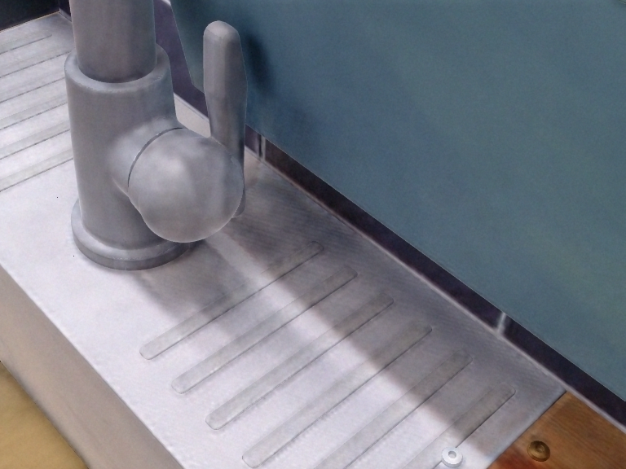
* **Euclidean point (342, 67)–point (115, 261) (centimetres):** 12.5
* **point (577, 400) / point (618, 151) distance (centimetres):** 13.3
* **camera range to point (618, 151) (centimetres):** 17.3
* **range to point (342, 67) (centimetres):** 23.3
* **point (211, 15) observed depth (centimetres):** 27.3
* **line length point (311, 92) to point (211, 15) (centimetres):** 4.7
